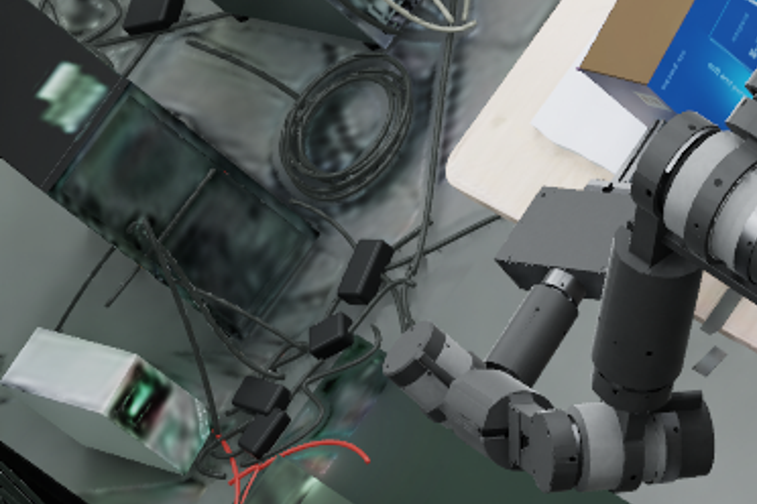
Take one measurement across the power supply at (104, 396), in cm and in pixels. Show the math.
Real size: about 23.7 cm
Edge pixels: (26, 344), (196, 457)
Size in pixels = sqrt((196 - 26)^2 + (457 - 344)^2) = 204 px
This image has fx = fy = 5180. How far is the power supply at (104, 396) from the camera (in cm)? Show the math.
Distance = focal length * real size / size in pixels = 5180 * 23.7 / 204 = 601.8 cm
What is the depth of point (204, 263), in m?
5.84
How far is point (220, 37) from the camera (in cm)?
624.4
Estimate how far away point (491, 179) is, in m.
4.77
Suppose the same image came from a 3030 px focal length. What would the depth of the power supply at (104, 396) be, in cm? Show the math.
Distance = focal length * real size / size in pixels = 3030 * 23.7 / 204 = 352.0 cm
